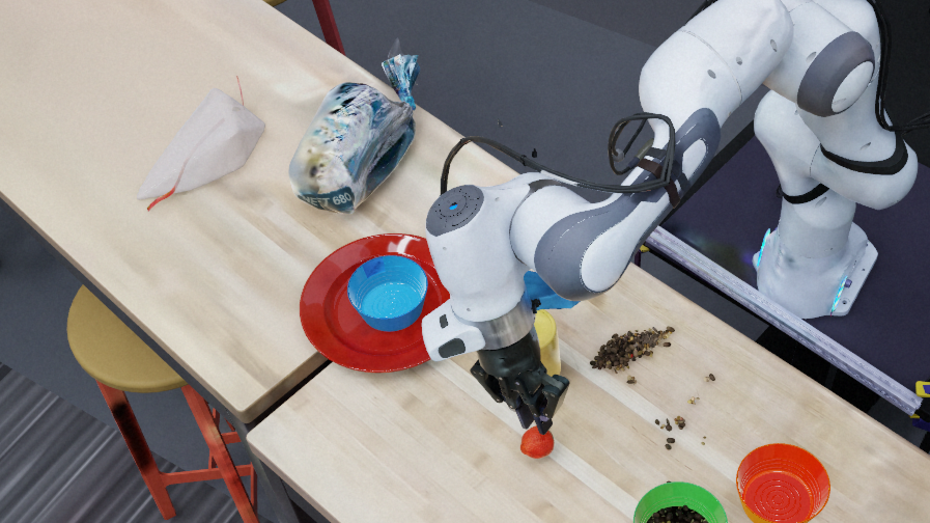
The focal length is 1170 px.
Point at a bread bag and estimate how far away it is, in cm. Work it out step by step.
Location: (361, 127)
Endpoints: (322, 101), (404, 154)
Apparent size = √((404 - 322)² + (154 - 101)²) = 98 px
Actual size ≈ 15.5 cm
Depth = focal length × actual size / apparent size = 1170 × 15.5 / 98 = 185.1 cm
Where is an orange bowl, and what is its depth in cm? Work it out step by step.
Location: (786, 471)
Endpoints: (742, 506), (823, 465)
Apparent size = √((823 - 742)² + (506 - 465)²) = 91 px
Actual size ≈ 12.3 cm
Depth = focal length × actual size / apparent size = 1170 × 12.3 / 91 = 158.1 cm
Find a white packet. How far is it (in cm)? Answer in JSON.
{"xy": [218, 129], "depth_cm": 190.0}
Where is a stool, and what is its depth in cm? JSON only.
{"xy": [100, 328], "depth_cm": 207.9}
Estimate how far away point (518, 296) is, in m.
1.299
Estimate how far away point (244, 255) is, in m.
1.827
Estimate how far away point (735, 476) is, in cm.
155.9
